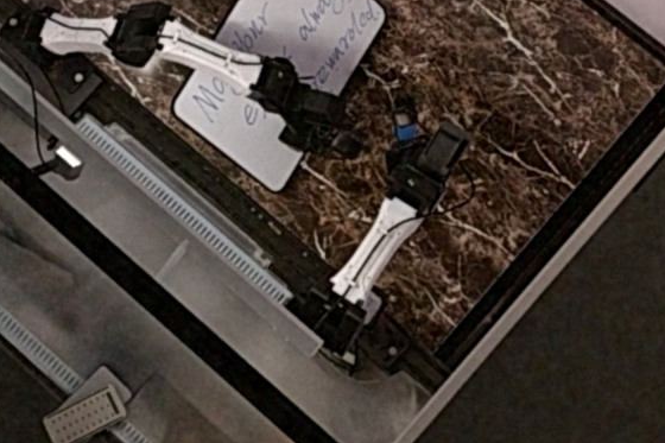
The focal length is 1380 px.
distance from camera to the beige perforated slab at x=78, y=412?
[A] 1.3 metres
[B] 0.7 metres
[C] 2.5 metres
C

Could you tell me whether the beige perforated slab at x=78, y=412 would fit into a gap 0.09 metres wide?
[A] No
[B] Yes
B

